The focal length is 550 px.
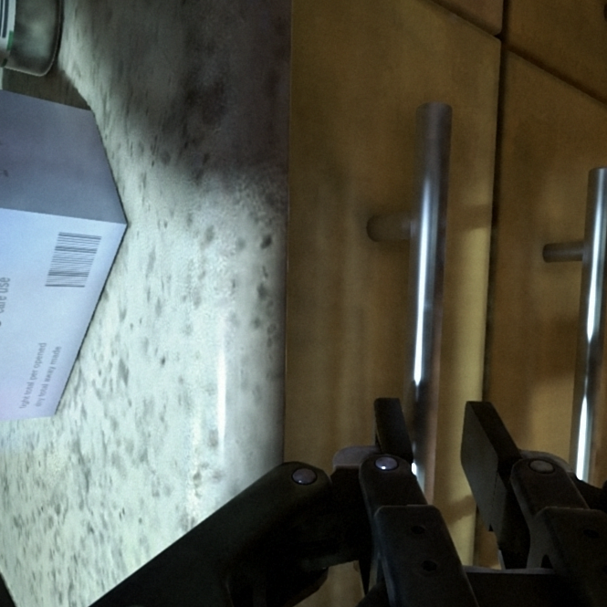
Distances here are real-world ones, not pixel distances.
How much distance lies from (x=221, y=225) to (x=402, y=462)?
7.1 centimetres

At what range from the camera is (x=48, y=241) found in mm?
168

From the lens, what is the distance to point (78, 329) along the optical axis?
0.676 ft

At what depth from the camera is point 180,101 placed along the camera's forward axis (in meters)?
0.146

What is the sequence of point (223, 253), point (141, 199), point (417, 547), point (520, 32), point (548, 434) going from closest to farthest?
1. point (417, 547)
2. point (223, 253)
3. point (141, 199)
4. point (520, 32)
5. point (548, 434)

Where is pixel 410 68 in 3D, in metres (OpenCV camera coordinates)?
(0.041, -0.087, 0.216)

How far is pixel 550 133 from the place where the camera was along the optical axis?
27.6 centimetres

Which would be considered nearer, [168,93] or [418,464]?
[168,93]

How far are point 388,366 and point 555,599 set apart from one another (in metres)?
0.131

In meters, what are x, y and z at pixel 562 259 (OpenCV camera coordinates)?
(0.128, -0.021, 0.268)

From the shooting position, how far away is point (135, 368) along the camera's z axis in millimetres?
171

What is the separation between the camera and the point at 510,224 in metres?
0.257

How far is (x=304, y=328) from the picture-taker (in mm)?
187

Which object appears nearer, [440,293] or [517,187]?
[440,293]

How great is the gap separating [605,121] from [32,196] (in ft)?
0.962

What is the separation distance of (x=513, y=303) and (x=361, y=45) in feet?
0.439

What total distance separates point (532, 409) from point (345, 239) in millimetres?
149

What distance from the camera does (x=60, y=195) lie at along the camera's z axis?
168mm

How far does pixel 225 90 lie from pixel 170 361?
0.069 metres

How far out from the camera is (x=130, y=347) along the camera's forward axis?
0.174m

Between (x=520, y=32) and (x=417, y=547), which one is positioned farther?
(x=520, y=32)

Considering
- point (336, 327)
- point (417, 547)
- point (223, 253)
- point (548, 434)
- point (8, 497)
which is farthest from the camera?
point (8, 497)

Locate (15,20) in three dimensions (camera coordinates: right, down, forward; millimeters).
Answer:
(-106, -104, 222)
